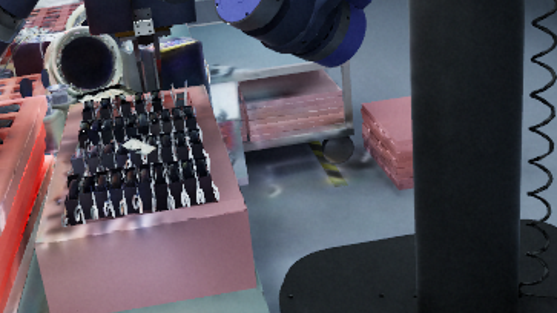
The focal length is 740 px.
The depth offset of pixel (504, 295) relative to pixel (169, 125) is 17.3 centimetres.
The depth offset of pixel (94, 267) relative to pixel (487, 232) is -34.5 centimetres.
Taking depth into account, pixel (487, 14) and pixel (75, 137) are 58.9 centimetres apart.
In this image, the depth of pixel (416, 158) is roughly 113.3 centimetres.
